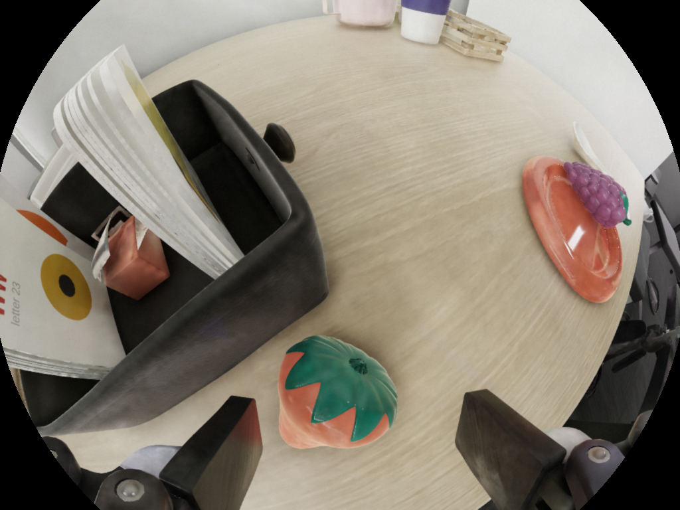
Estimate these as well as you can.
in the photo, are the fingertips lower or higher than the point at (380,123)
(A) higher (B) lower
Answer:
(B) lower
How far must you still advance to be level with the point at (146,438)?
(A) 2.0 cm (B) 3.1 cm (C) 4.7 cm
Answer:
(A) 2.0 cm
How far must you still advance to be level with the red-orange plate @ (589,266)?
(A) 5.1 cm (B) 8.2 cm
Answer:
(A) 5.1 cm
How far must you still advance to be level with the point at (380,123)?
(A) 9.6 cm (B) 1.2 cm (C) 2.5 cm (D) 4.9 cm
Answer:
(A) 9.6 cm
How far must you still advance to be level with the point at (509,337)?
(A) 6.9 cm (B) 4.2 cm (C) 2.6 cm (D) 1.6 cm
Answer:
(B) 4.2 cm
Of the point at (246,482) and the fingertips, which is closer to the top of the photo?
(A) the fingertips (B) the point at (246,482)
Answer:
(A) the fingertips
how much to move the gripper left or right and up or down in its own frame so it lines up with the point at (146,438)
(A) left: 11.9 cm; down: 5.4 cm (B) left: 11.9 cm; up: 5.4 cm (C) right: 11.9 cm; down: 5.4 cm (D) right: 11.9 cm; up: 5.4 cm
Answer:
(A) left: 11.9 cm; down: 5.4 cm
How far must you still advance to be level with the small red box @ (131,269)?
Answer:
2.0 cm
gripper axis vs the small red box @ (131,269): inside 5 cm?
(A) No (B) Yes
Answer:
(A) No
